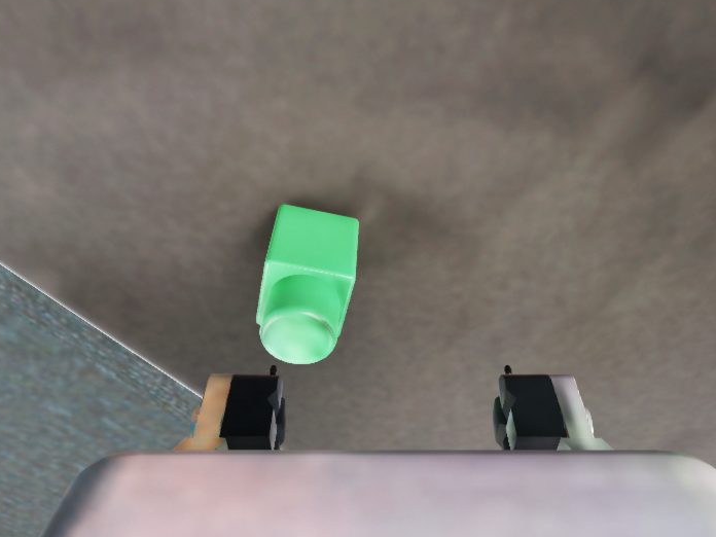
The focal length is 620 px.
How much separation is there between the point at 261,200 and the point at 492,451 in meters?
0.172

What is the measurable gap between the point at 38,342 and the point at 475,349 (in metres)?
1.032

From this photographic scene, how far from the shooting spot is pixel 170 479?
7.3 cm

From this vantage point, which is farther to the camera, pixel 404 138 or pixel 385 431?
pixel 385 431

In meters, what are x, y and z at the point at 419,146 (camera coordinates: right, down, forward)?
(0.022, -0.043, 0.217)

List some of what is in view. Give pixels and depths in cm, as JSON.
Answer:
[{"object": "green toy block bottle", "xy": [290, 297], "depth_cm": 19.9}]

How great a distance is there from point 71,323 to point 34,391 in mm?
220

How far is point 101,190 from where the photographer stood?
0.234 metres

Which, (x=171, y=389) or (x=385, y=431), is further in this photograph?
(x=171, y=389)

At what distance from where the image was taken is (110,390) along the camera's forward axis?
1176mm

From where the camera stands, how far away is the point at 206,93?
208mm

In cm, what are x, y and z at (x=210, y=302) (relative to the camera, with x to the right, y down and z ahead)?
(-6.4, 1.5, 26.8)

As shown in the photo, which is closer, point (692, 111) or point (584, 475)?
point (584, 475)

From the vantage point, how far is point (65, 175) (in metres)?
0.230

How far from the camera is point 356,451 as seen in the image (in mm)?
78

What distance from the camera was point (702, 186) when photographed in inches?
8.76

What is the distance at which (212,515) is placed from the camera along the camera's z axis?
0.224 feet

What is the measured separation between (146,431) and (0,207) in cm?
110.9
